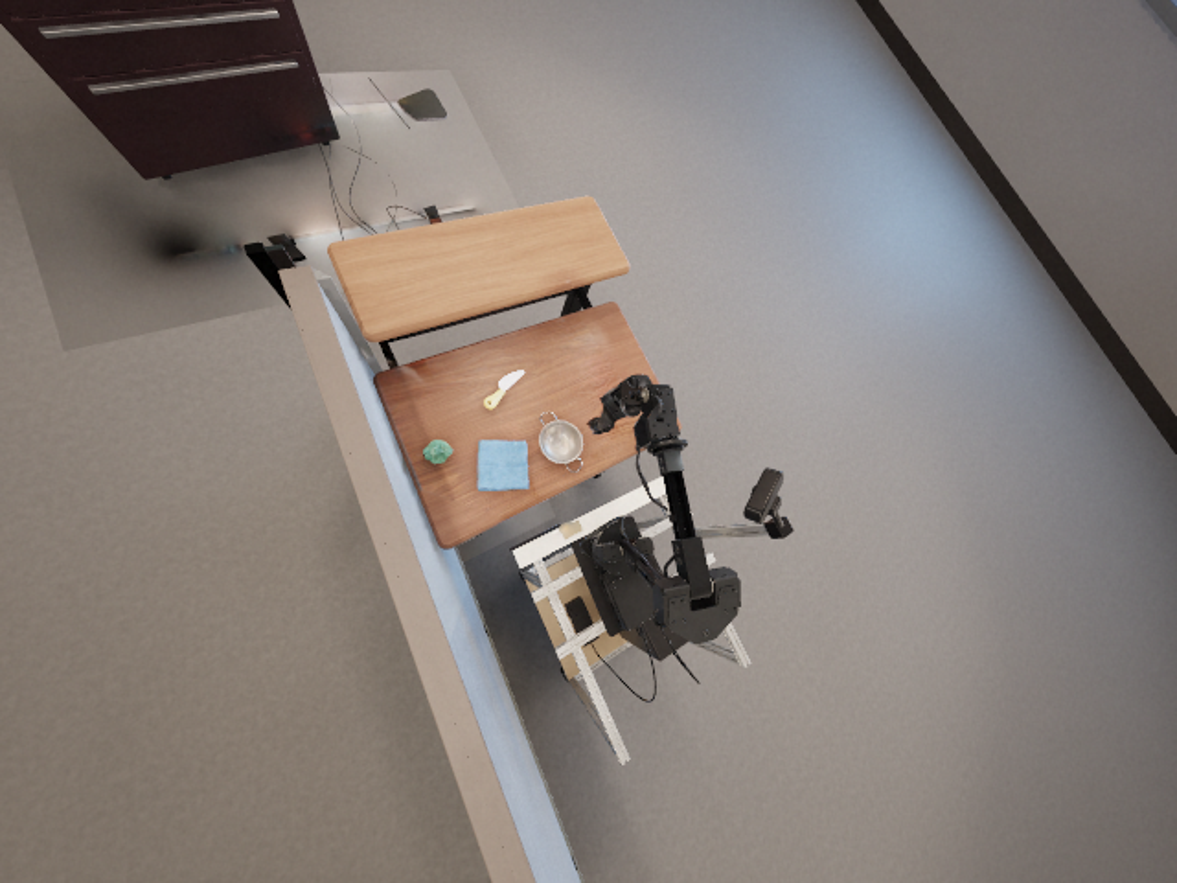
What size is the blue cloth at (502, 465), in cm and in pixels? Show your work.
Actual size ~ 10.9 cm
Opposite edges: (502, 440), (502, 491)
Size in pixels = 491 - 440 = 51 px
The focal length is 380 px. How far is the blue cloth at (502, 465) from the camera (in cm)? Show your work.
Distance from the camera = focal length * actual size / size in pixels = 380 * 10.9 / 51 = 81.2 cm
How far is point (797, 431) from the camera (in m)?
1.82
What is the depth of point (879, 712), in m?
1.55
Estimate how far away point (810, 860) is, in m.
1.33
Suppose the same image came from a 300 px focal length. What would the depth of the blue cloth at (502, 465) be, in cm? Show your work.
Distance from the camera = focal length * actual size / size in pixels = 300 * 10.9 / 51 = 64.1 cm
